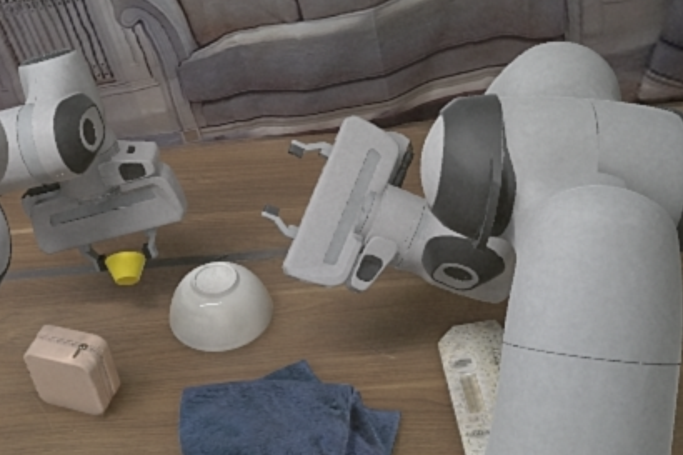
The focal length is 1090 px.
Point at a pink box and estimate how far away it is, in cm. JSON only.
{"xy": [59, 379], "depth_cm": 133.3}
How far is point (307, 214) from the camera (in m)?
1.26
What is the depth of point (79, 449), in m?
1.33
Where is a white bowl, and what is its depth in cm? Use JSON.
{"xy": [212, 319], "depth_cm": 139.6}
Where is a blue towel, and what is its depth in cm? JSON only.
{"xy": [230, 440], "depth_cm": 121.0}
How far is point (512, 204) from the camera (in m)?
0.74
